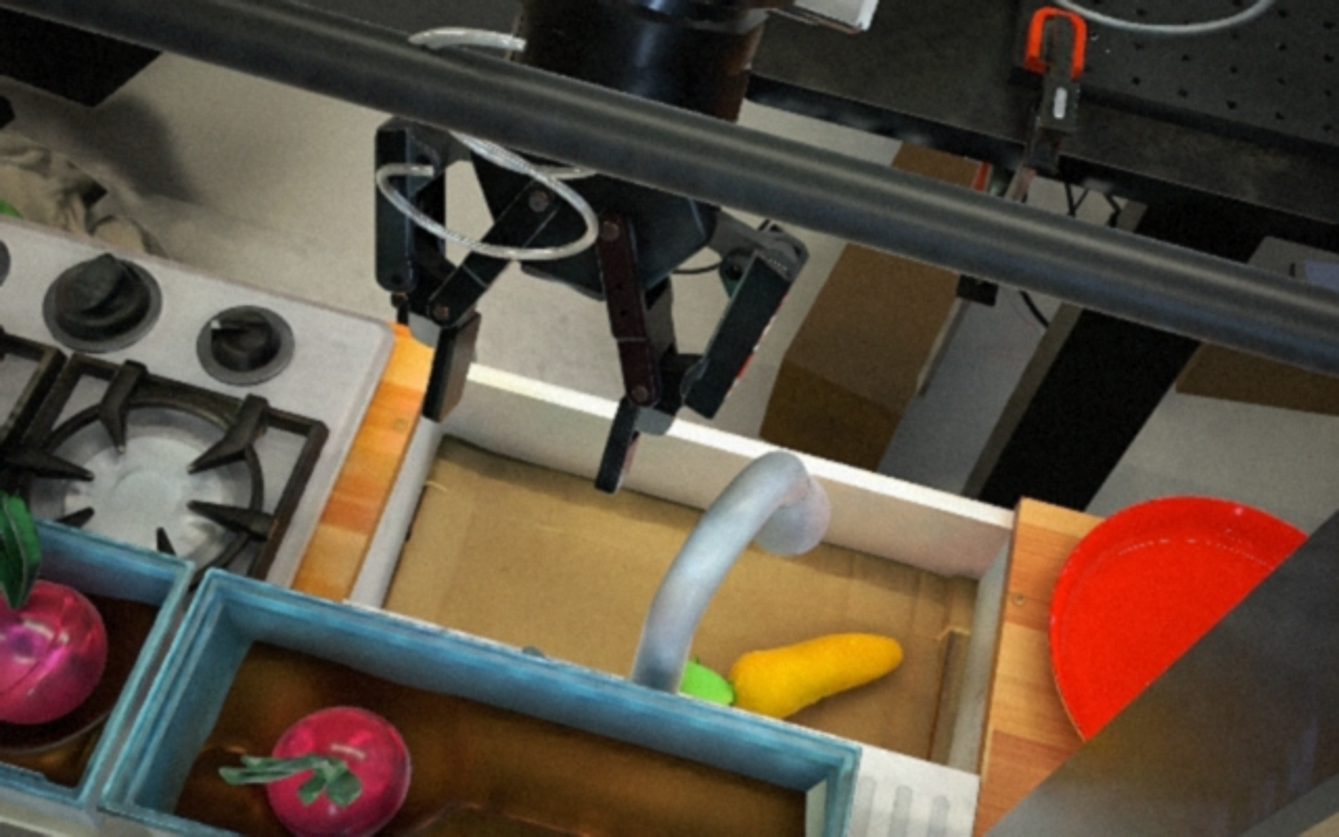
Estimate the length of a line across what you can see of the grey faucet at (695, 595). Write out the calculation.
True size ≈ 10.1 cm
Opposite edges: (634, 662), (809, 474)
Size in pixels = √((809 - 634)² + (662 - 474)²) = 257 px
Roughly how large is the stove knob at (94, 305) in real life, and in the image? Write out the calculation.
True size ≈ 4.9 cm
Opposite edges: (67, 334), (133, 267)
Size in pixels = √((133 - 67)² + (334 - 267)²) = 94 px
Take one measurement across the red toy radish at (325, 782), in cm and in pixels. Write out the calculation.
True size ≈ 5.3 cm
Opposite edges: (276, 813), (401, 736)
Size in pixels = √((401 - 276)² + (813 - 736)²) = 147 px
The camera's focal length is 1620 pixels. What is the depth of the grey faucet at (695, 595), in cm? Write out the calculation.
Distance = focal length × true size / size in pixels = 1620 × 10.1 / 257 = 63.7 cm
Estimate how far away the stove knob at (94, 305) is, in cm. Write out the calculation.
Distance = focal length × true size / size in pixels = 1620 × 4.9 / 94 = 84.4 cm
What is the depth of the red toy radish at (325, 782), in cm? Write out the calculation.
Distance = focal length × true size / size in pixels = 1620 × 5.3 / 147 = 58.4 cm
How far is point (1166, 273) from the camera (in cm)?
32.0
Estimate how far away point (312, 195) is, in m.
1.62
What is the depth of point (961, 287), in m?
0.87
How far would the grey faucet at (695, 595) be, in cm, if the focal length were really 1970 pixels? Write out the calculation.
Distance = focal length × true size / size in pixels = 1970 × 10.1 / 257 = 77.4 cm
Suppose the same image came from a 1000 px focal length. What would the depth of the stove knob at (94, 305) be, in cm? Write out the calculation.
Distance = focal length × true size / size in pixels = 1000 × 4.9 / 94 = 52.1 cm
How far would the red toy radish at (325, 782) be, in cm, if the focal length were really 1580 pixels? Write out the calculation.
Distance = focal length × true size / size in pixels = 1580 × 5.3 / 147 = 57.0 cm
